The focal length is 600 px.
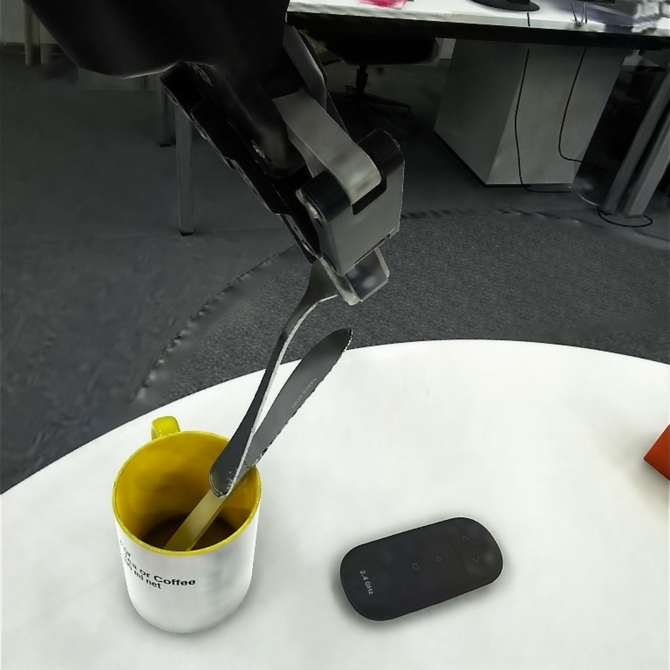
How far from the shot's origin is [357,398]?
54.2 centimetres

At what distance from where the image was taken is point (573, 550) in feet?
1.490

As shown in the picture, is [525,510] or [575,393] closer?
[525,510]

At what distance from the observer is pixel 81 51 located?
14.1 centimetres

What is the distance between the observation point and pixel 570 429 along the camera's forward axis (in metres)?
0.549

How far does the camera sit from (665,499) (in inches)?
19.83

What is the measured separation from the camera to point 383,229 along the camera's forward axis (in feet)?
0.609

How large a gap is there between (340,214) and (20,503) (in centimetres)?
38.0

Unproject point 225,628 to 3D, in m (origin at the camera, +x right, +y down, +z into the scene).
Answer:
(-0.069, 0.184, 0.378)

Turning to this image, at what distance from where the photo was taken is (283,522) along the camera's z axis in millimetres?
439

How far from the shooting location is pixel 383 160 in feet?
0.484

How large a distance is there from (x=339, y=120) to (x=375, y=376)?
396 mm

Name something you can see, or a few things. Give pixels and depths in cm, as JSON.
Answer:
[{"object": "silver fork", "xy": [219, 474], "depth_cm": 31.1}, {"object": "silver knife", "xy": [275, 424], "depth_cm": 35.0}]

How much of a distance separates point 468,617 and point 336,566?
9.4 centimetres

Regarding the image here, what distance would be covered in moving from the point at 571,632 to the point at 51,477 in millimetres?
381

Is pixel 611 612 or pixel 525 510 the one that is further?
pixel 525 510

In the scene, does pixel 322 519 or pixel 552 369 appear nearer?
pixel 322 519

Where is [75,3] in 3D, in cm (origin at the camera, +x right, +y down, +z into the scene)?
(-5.5, -7.1, 12.9)
